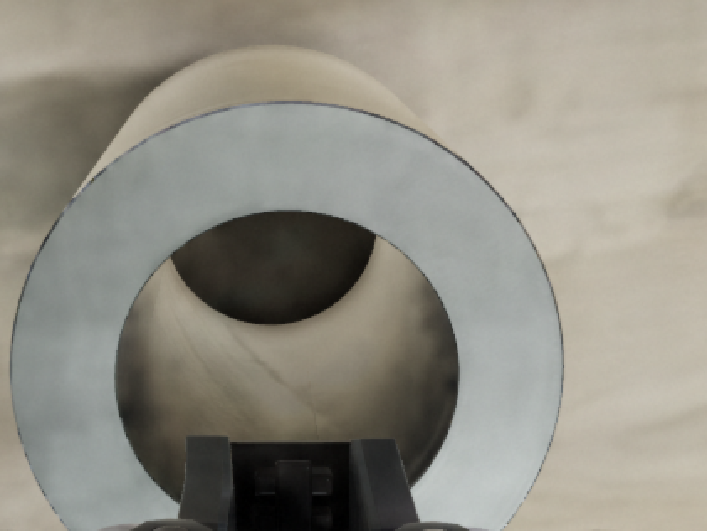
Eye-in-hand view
Work out how far the spot at (427,467) is from the silver metal cylinder at (457,301). Report lengths in cm.
Answer: 3.2 centimetres
camera to the silver metal cylinder at (457,301) distance pls
Report lengths in cm.
Answer: 24.6 centimetres
Would the spot at (291,251) be more than 87 centimetres from the camera in this shot?
Answer: nope
Estimate the distance that separates the spot at (571,36) and the spot at (150,157). Report lengths in cm.
Answer: 18.8 centimetres
